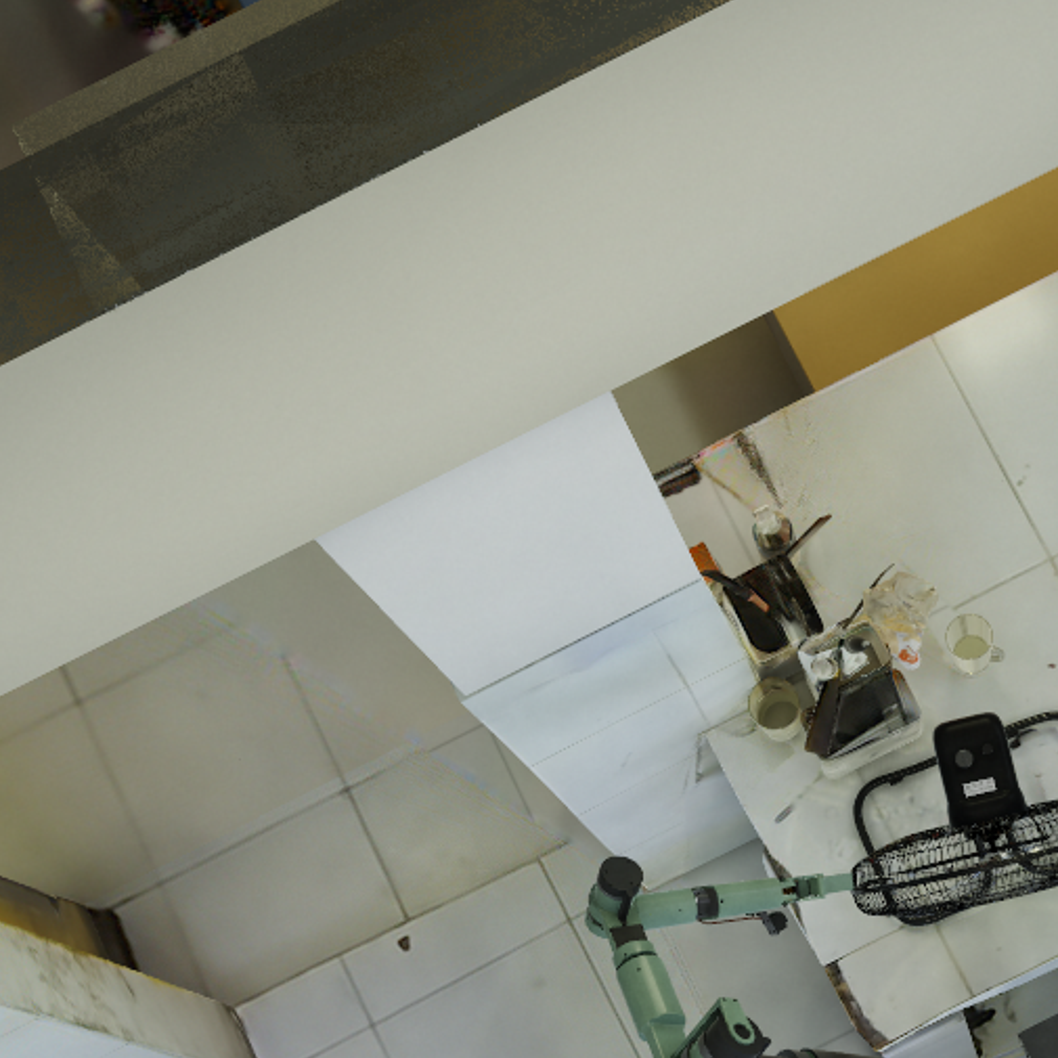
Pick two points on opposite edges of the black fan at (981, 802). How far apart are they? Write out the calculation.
True span ≈ 20.1 cm
Edge pixels: (961, 717), (994, 858)
Span in the image = √((994 − 961)² + (858 − 717)²) = 145 px
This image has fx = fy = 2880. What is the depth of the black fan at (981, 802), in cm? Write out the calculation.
Distance from the camera = focal length × true span ÷ span in the image = 2880 × 20.1 ÷ 145 = 399.2 cm
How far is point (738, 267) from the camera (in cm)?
270.8
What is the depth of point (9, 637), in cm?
271.8
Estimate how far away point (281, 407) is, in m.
2.522
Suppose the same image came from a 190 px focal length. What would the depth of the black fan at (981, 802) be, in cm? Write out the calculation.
Distance from the camera = focal length × true span ÷ span in the image = 190 × 20.1 ÷ 145 = 26.3 cm
